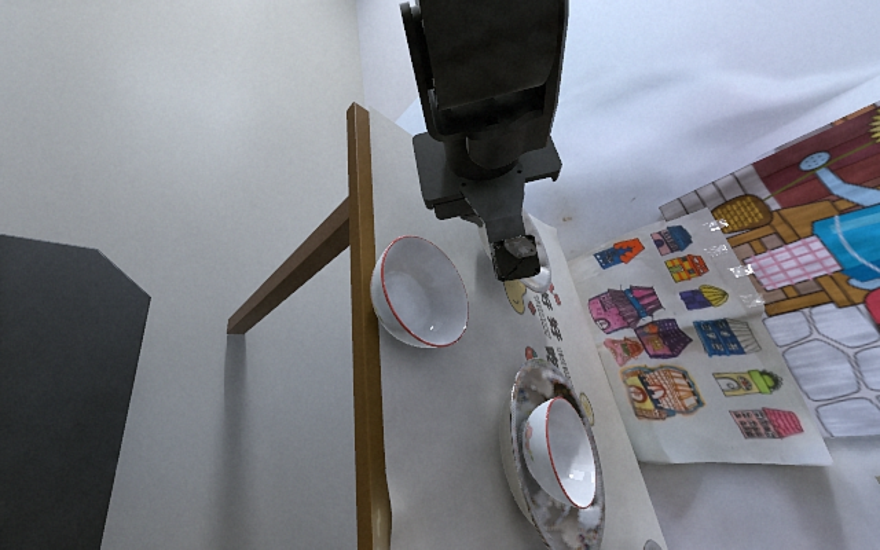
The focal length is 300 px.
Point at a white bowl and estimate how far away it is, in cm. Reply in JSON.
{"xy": [404, 281], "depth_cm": 24.6}
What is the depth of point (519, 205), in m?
0.204
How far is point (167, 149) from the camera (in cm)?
73.5
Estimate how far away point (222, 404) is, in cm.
61.9
